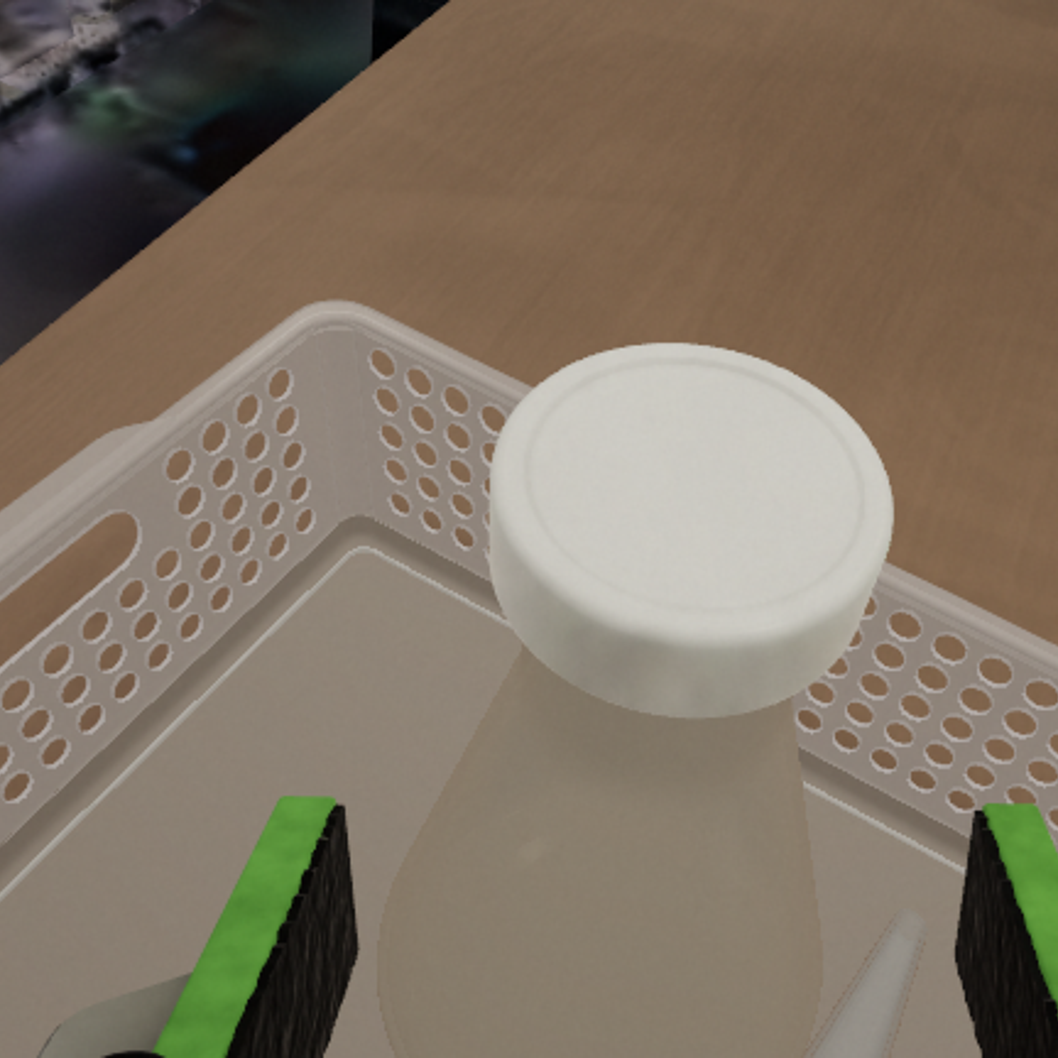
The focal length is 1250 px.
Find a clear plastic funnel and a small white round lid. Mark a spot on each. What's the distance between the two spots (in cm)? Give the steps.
Clear plastic funnel: pixel (875, 1017), depth ≈ 27.0 cm
Small white round lid: pixel (765, 569), depth ≈ 15.9 cm
Difference across the image ≈ 10.4 cm
Depth difference = 27.0 − 15.9 = 11.1 cm
Distance = √(difference across the image² + depth difference²) = √(10.4² + 11.1²) = 15.2 cm
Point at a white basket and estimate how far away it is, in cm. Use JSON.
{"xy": [356, 657], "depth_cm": 33.9}
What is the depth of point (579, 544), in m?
0.157
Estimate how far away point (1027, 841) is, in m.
0.140
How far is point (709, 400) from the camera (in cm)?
17.7
